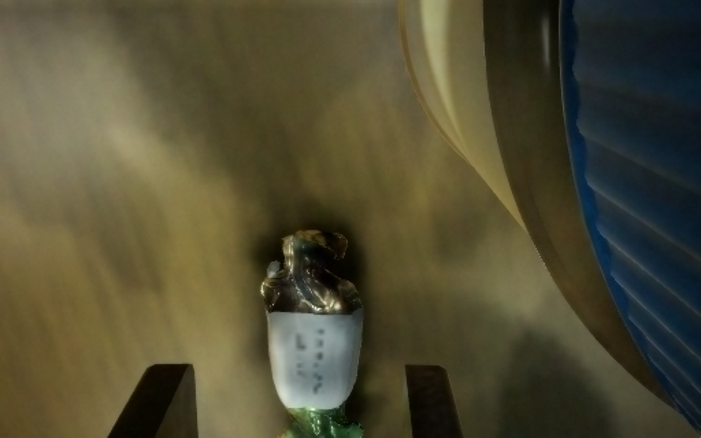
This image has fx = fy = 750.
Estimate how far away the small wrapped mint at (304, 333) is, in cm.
15.3
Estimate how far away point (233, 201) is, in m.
0.154
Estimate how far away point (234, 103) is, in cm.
14.9
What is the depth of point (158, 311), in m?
0.161
